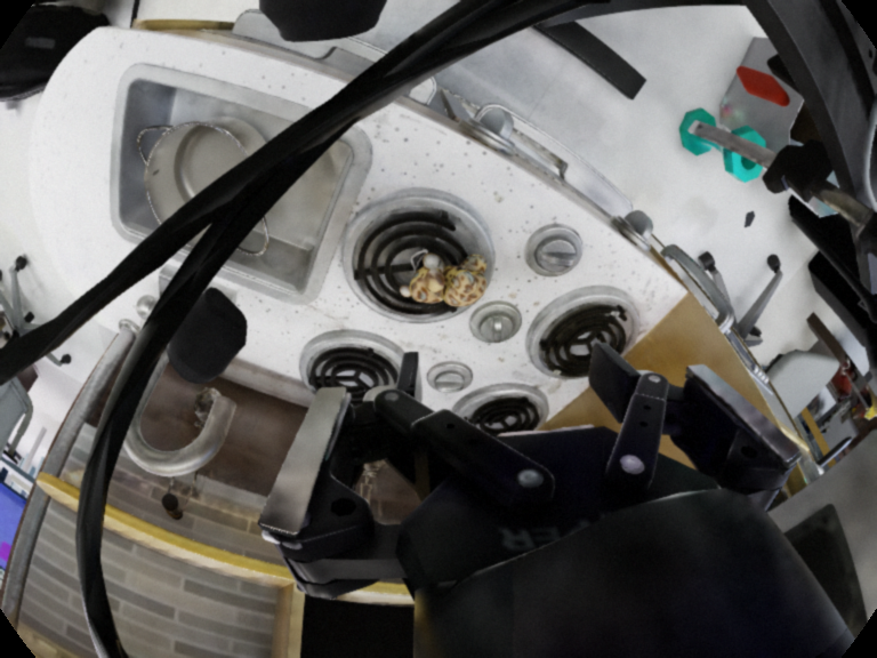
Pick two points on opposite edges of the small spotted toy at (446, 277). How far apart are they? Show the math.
Real size ≈ 5.6 cm
Endpoints: (414, 274), (486, 282)
Size in the image = √((486 − 414)² + (282 − 274)²) = 72 px
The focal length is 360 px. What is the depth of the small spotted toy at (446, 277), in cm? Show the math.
Depth = focal length × real size / size in the image = 360 × 5.6 / 72 = 28.0 cm
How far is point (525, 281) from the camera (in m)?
0.327
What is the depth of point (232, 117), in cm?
26.3
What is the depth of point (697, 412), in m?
0.105
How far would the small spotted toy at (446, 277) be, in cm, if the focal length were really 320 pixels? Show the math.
Depth = focal length × real size / size in the image = 320 × 5.6 / 72 = 24.9 cm
